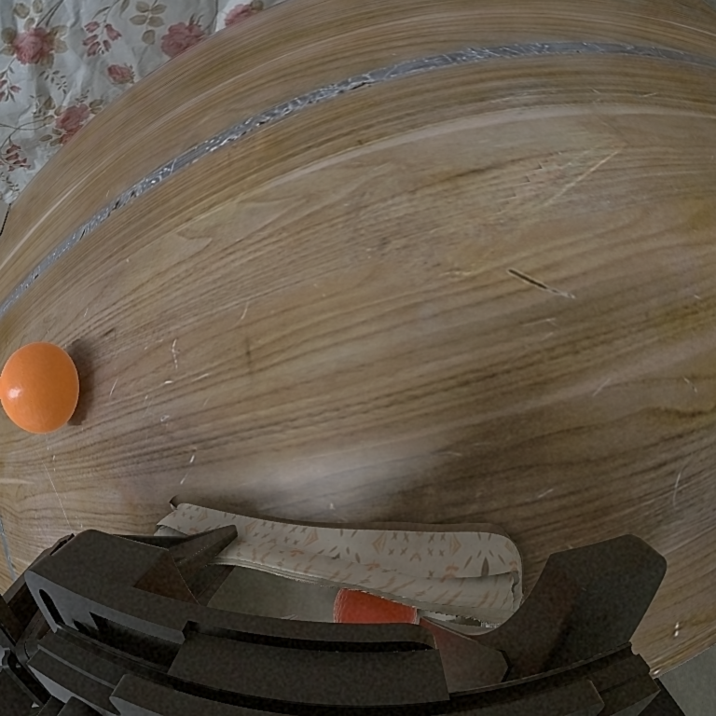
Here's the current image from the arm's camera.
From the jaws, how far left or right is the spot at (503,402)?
right by 6.9 centimetres

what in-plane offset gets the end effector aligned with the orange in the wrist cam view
left by 23.9 centimetres, up by 8.1 centimetres

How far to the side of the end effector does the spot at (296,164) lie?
left by 4.4 centimetres

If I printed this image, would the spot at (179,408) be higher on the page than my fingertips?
yes

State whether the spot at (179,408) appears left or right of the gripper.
left

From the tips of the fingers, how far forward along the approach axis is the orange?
about 6.1 centimetres

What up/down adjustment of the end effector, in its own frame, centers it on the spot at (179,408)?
up by 7.4 centimetres

